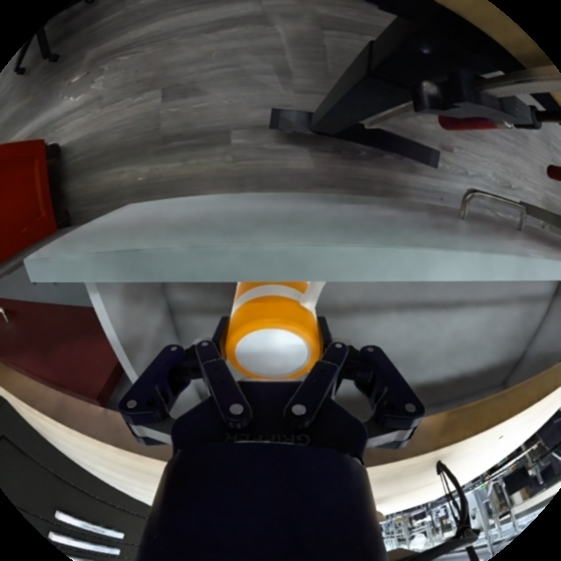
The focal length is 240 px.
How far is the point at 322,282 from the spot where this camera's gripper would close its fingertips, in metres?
0.051

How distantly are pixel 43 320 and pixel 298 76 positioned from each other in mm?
997

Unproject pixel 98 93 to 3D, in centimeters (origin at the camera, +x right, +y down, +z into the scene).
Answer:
(-79.4, -81.7, 60.2)

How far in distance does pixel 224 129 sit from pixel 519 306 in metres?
0.977

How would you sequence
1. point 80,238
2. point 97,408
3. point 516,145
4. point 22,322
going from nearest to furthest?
point 80,238
point 97,408
point 22,322
point 516,145

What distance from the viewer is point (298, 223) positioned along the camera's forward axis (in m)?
0.119

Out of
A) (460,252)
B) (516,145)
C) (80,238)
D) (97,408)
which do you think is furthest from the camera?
(516,145)

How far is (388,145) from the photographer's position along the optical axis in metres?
0.691

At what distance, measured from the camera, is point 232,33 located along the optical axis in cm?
54.5

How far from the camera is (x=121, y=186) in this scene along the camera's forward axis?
0.822 meters

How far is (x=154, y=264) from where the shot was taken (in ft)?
0.315

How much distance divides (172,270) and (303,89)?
2.952 ft

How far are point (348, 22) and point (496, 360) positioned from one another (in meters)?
1.177

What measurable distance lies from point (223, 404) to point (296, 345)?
0.253 ft

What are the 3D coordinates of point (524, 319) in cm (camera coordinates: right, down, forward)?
(45.1, 7.2, 27.6)

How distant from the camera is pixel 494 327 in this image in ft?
0.913

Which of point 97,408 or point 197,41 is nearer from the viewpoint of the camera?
point 97,408

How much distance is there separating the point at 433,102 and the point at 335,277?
11.9 centimetres

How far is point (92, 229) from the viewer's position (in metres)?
0.136

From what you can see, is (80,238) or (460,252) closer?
(460,252)

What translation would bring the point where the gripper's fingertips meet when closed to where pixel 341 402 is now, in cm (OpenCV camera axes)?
(10.2, 16.0, 15.4)

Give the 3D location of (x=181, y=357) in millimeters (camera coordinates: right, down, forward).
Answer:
(-57, 44, 126)

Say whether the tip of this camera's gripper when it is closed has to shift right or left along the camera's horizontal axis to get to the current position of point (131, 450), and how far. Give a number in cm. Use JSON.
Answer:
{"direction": "left", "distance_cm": 11.4}

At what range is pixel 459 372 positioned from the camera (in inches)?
12.82

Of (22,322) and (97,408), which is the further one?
(22,322)

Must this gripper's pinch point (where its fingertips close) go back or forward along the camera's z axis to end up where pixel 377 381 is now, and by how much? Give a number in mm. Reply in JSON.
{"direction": "back", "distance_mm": 76}

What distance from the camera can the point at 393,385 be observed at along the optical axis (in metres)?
0.099
